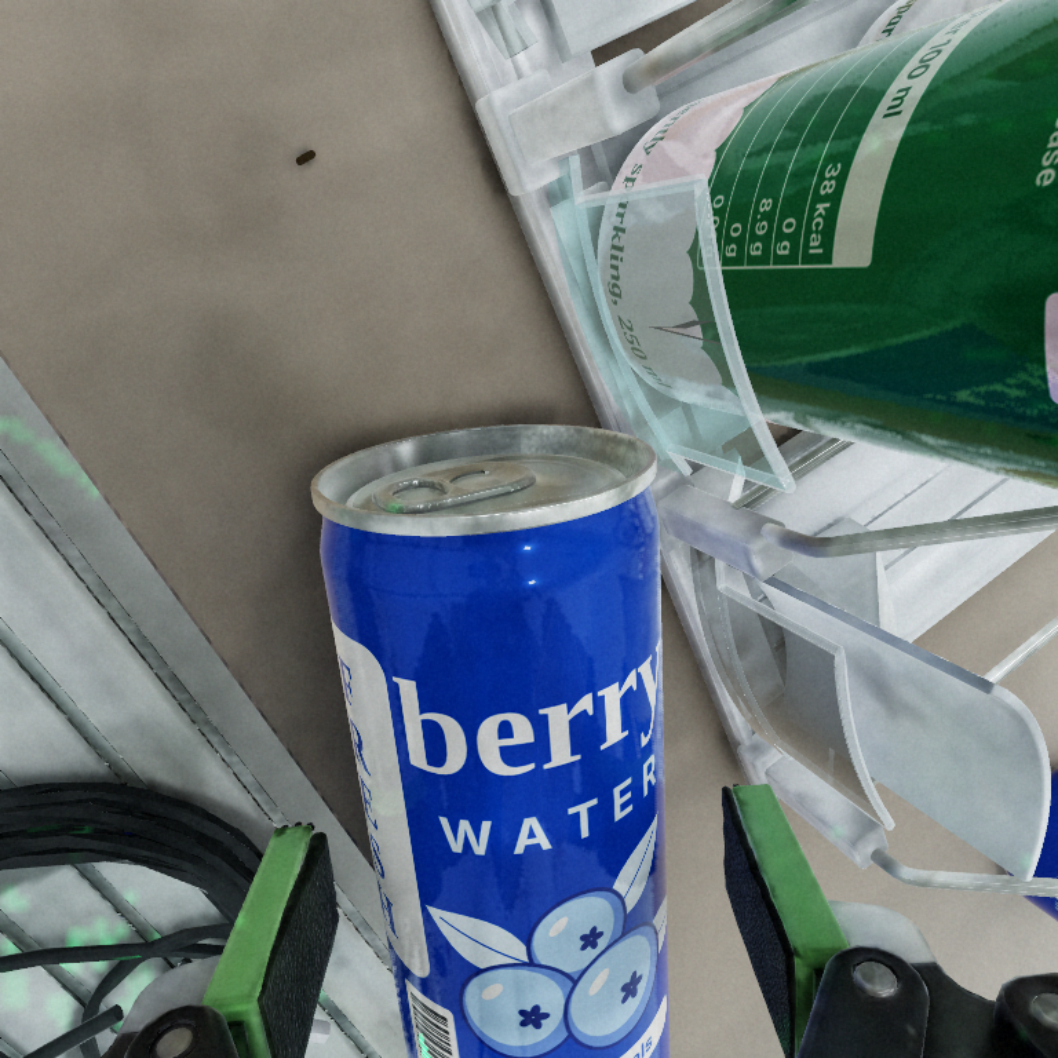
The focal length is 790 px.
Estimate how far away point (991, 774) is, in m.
0.136
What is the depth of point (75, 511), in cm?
24.9
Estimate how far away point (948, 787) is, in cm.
14.5
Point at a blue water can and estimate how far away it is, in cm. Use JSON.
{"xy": [486, 699], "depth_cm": 10.4}
